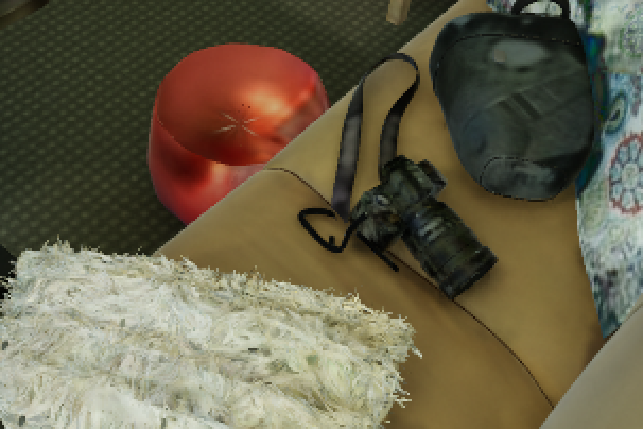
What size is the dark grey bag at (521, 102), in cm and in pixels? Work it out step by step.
Physical size ≈ 27.3 cm
Opposite edges: (489, 10), (555, 197)
Size in the image = √((555 - 489)² + (197 - 10)²) = 198 px
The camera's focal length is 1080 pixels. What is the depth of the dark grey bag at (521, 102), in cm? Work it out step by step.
Depth = focal length · physical size / size in the image = 1080 · 27.3 / 198 = 148.9 cm
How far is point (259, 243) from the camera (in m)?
1.410
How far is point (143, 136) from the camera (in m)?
2.185
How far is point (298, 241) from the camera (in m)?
1.424
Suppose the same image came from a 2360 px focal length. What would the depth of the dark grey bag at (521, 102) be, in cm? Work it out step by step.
Depth = focal length · physical size / size in the image = 2360 · 27.3 / 198 = 325.4 cm
